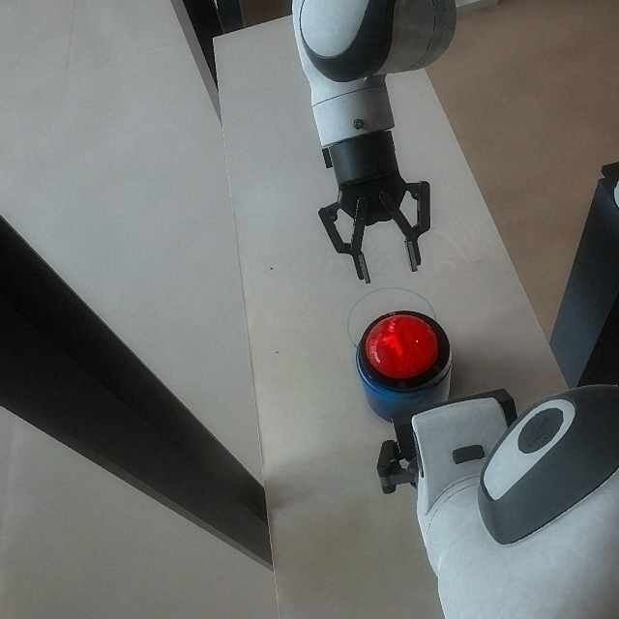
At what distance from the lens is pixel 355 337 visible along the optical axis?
79.1 centimetres

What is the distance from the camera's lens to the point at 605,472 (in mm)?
288

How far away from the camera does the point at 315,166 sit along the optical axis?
980mm

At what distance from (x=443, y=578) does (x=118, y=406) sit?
0.244 meters

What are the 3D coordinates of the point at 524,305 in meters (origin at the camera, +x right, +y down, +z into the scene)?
(0.283, -0.006, 0.767)

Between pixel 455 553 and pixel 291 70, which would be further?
pixel 291 70

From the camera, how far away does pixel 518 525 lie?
12.13 inches

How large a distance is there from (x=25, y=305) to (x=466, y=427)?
0.292 metres

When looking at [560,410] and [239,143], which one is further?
[239,143]

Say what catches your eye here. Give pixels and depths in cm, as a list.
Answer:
- button (400, 350): 63.1 cm

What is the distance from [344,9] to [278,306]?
434 millimetres

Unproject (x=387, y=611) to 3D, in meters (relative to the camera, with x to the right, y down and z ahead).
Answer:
(0.082, 0.316, 0.610)

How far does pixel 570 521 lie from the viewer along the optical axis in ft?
0.961

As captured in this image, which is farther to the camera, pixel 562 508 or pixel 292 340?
pixel 292 340

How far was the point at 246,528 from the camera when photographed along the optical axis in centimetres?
75.3

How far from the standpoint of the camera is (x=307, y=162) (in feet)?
3.246

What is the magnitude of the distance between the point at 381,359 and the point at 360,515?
185mm

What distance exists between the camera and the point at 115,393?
0.400m
